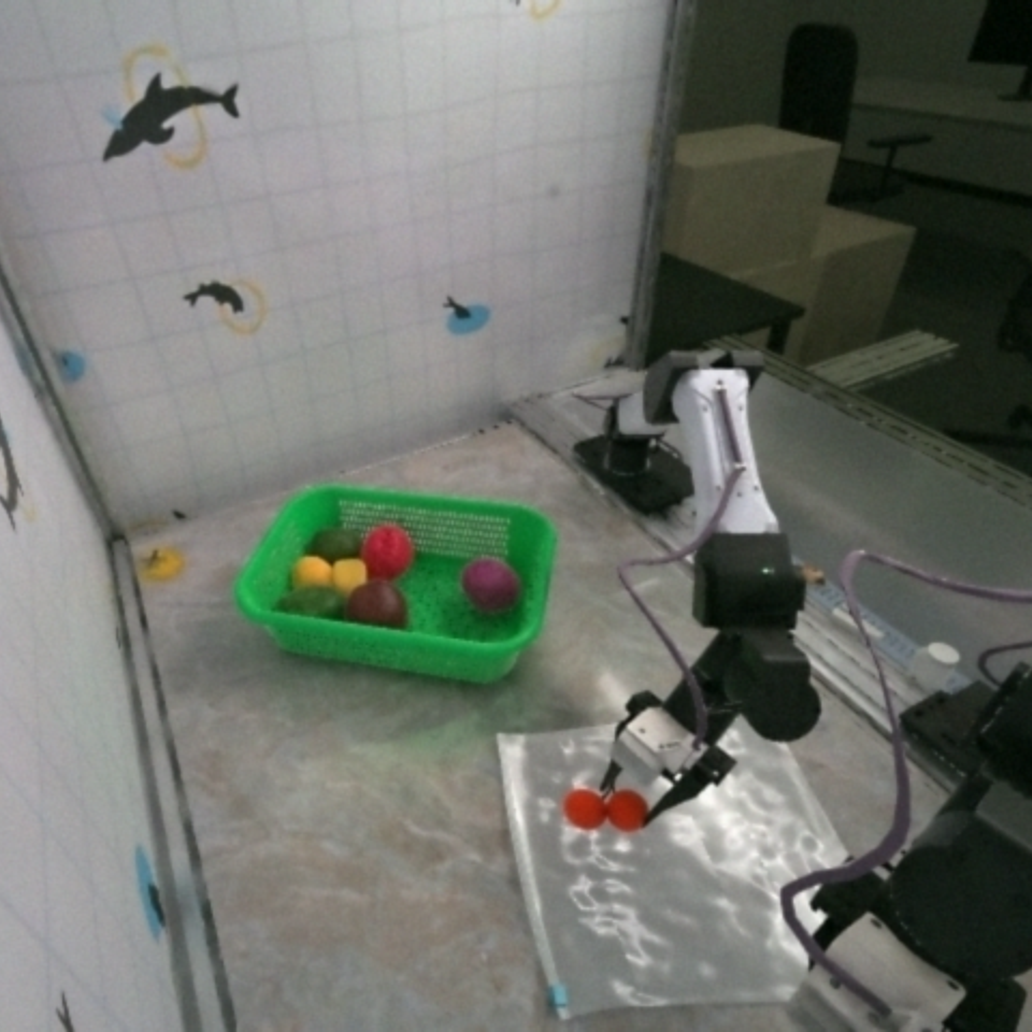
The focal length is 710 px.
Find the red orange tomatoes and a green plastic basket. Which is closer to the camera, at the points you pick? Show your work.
Red orange tomatoes: at (624, 811), depth ≈ 65.5 cm
Green plastic basket: at (523, 523), depth ≈ 94.7 cm
Compare the depths: 65.5 < 94.7
Closer to the camera: red orange tomatoes
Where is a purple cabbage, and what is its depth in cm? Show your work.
Location: (489, 588)
Edge pixels: (460, 584), (520, 584)
Span in pixels = 520 − 460 = 60 px
Real span ≈ 7.5 cm
Depth = focal length × real span ÷ span in pixels = 710 × 7.5 ÷ 60 = 88.8 cm
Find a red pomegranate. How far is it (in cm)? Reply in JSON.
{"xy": [383, 547], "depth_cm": 96.0}
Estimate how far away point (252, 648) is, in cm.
91.5
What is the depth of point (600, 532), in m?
1.05
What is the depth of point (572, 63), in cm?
106.8
